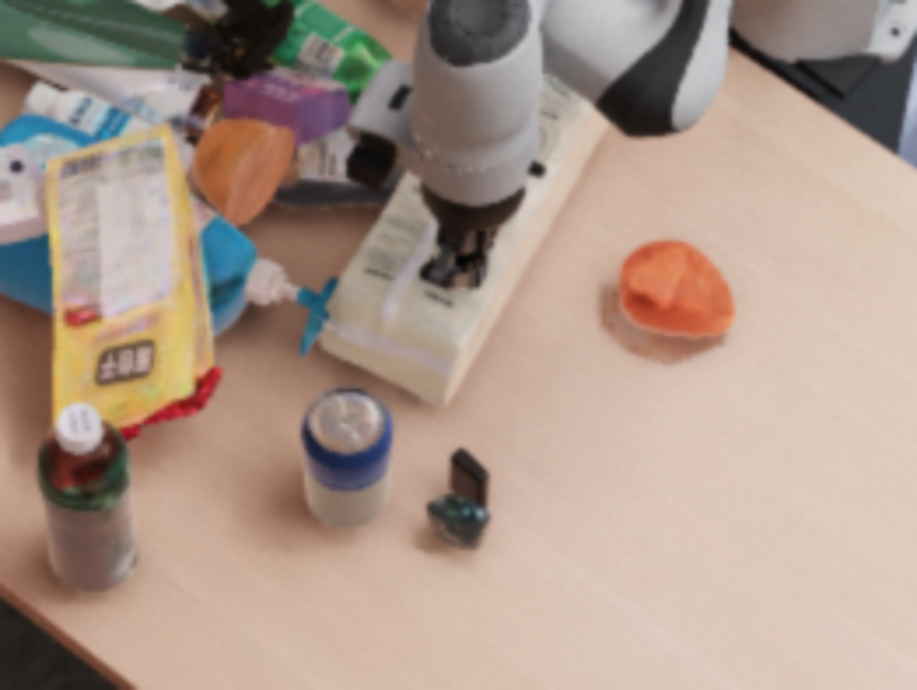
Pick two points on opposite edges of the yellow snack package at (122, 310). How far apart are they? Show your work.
Real size ≈ 20.7 cm
Edges: (93, 144), (142, 422)
Size in pixels = sqrt((142 - 93)^2 + (422 - 144)^2) = 282 px
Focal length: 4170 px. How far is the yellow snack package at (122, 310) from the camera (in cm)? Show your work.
Depth = focal length * real size / size in pixels = 4170 * 20.7 / 282 = 306.1 cm
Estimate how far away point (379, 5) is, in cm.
329.3
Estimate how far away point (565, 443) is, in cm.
308.2
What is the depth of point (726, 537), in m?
3.046
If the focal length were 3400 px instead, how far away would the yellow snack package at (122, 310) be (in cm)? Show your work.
Depth = focal length * real size / size in pixels = 3400 * 20.7 / 282 = 249.6 cm
